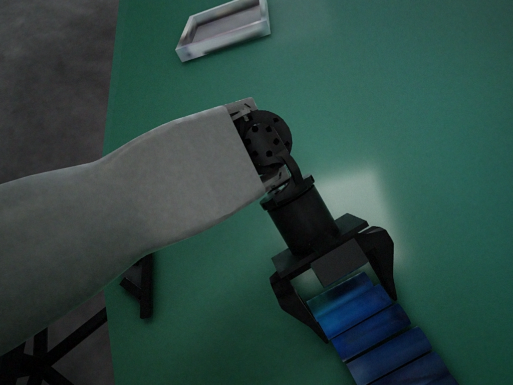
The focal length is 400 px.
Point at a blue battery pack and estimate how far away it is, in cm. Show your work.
Position in the image: (358, 292)
Edges: (338, 284), (360, 321)
Span in the image = sqrt((360 - 338)**2 + (321 - 284)**2) = 43 px
Actual span ~ 4.5 cm
Depth = focal length * actual span / span in the image = 400 * 4.5 / 43 = 41.9 cm
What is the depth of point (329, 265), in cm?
32.7
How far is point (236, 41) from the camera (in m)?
0.75
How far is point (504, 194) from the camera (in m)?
0.47
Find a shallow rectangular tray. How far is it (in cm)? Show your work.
Position in the image: (228, 24)
Edges: (179, 40), (268, 12)
Span in the image = sqrt((268 - 179)**2 + (40 - 12)**2) = 93 px
Actual span ~ 17.6 cm
Depth = focal length * actual span / span in the image = 400 * 17.6 / 93 = 75.7 cm
